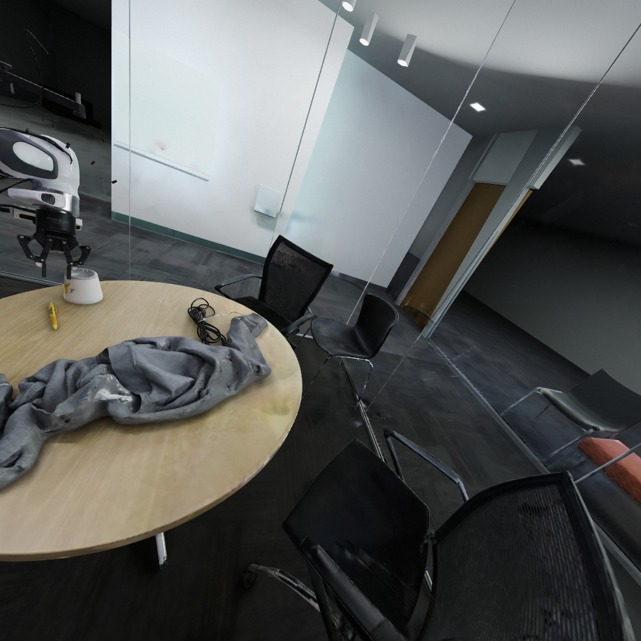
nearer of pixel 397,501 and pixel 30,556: Pixel 30,556.
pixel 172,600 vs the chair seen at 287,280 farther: The chair seen at 287,280.
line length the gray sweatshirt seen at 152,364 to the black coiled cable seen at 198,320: 312 millimetres.
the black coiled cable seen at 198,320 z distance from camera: 891 millimetres.
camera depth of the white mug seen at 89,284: 780 millimetres.
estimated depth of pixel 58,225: 644 millimetres.
